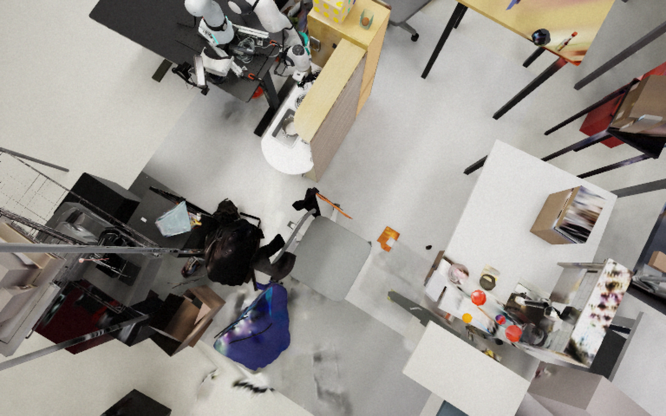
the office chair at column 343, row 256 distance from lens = 7.2 feet.
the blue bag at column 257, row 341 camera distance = 8.1 feet.
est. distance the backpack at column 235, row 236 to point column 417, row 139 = 5.5 feet.
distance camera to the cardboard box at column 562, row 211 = 6.2 feet.
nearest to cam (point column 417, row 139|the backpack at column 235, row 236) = The backpack at column 235, row 236.
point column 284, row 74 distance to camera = 9.4 feet.
